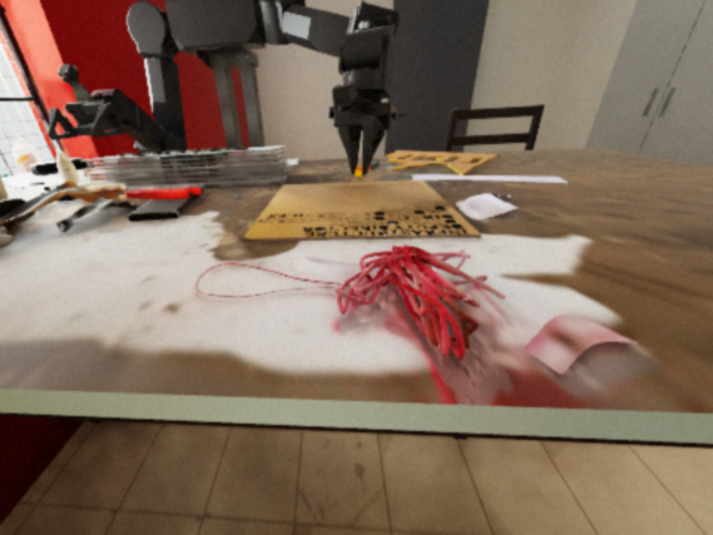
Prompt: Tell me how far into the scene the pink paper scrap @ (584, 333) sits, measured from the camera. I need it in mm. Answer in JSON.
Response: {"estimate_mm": 223}

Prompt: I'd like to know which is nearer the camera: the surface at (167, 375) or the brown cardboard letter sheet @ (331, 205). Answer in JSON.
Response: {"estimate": "surface at (167, 375)"}

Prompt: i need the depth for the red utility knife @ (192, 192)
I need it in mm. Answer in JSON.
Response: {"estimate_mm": 511}

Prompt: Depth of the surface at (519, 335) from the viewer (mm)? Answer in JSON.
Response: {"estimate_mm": 232}

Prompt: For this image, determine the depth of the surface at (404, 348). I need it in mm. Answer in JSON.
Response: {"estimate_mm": 214}

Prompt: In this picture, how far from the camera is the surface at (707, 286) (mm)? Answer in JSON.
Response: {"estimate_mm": 299}

